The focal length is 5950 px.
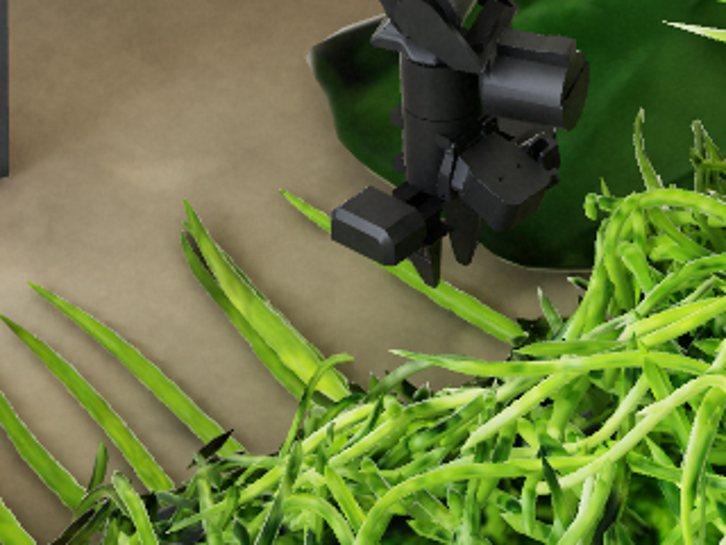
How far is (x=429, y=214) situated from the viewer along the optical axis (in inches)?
166.28

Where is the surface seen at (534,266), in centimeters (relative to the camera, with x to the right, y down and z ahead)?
(12.5, -0.4, 434.9)

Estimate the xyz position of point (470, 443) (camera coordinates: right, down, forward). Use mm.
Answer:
(70, 110, 3841)

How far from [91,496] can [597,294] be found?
379 millimetres

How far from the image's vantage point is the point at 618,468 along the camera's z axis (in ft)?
12.420

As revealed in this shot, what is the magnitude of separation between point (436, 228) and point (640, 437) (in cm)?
52.1

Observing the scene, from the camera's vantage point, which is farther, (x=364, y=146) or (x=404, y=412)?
(x=364, y=146)

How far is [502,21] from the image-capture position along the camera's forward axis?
4175 mm

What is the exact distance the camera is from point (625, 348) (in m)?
3.804

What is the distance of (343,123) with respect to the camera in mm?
4428

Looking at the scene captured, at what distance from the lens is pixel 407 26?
4.139 m

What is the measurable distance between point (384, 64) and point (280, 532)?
2.066 ft

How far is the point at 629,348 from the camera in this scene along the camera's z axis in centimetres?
379.2

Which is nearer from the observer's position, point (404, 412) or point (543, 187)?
point (404, 412)

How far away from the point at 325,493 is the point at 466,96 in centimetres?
43.0

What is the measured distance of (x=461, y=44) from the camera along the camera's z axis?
4.131 meters
